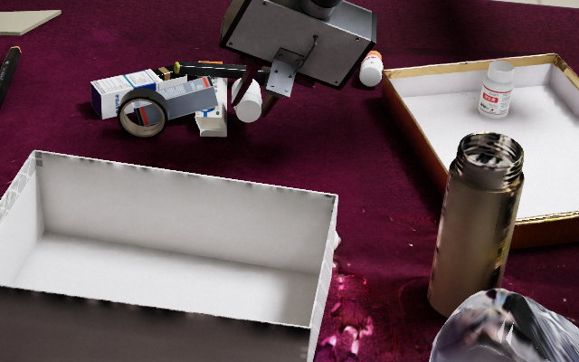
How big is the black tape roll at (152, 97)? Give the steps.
Actual size ~ 5.9 cm
Edge pixels: (138, 138), (148, 88)
Size in pixels = sqrt((148 - 138)**2 + (138 - 88)**2) = 51 px
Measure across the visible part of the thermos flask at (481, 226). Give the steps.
Actual size ~ 6.4 cm
Edge pixels: (440, 219), (512, 232)
Size in pixels = sqrt((512 - 440)**2 + (232 - 219)**2) = 73 px
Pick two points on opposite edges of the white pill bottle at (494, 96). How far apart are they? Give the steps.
Actual size ~ 3.5 cm
Edge pixels: (481, 94), (510, 100)
Size in pixels = sqrt((510 - 481)**2 + (100 - 94)**2) = 30 px
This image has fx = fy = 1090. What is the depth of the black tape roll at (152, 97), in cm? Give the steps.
Distance from the camera = focal length * actual size / size in pixels = 1090 * 5.9 / 51 = 126.1 cm
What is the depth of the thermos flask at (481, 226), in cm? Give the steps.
Distance from the camera = focal length * actual size / size in pixels = 1090 * 6.4 / 73 = 95.6 cm
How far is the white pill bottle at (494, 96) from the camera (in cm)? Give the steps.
Distance from the camera = focal length * actual size / size in pixels = 1090 * 3.5 / 30 = 127.2 cm
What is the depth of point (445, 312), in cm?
100.9
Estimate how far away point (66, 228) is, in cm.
107.0
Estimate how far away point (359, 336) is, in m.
0.982
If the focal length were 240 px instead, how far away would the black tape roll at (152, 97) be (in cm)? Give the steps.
Distance from the camera = focal length * actual size / size in pixels = 240 * 5.9 / 51 = 27.8 cm
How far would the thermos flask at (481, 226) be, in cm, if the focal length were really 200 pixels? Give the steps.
Distance from the camera = focal length * actual size / size in pixels = 200 * 6.4 / 73 = 17.5 cm
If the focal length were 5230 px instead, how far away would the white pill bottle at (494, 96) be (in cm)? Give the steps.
Distance from the camera = focal length * actual size / size in pixels = 5230 * 3.5 / 30 = 610.2 cm
